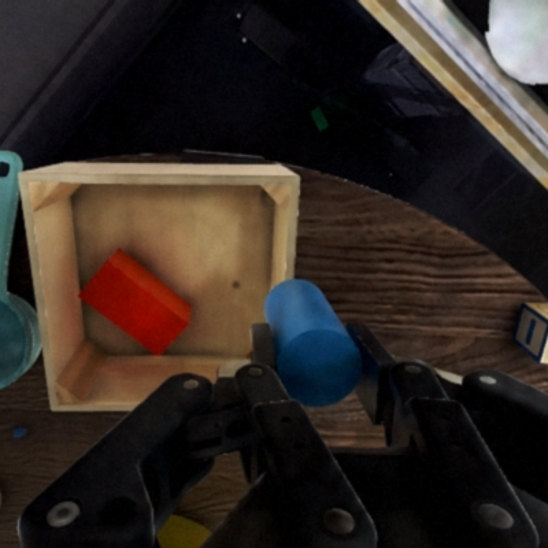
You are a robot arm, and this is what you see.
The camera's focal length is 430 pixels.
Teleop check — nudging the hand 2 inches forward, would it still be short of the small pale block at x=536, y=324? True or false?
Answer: true
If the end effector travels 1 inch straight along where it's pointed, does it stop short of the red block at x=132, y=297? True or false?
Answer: true
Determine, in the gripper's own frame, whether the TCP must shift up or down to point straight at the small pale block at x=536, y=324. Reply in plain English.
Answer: It's down in the gripper's frame.
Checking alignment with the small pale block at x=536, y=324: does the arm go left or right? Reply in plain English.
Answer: The small pale block at x=536, y=324? right.
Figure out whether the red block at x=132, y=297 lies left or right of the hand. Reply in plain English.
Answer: Pretty sure it's left.
